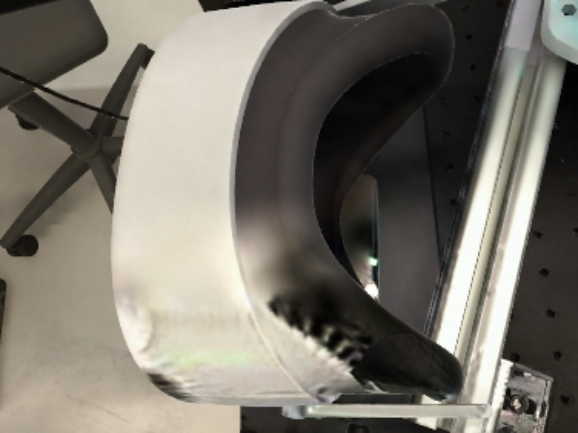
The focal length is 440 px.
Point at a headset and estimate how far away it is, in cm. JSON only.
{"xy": [200, 244], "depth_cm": 14.4}
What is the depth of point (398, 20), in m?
0.166
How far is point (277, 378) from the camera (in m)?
0.144
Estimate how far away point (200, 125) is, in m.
0.154
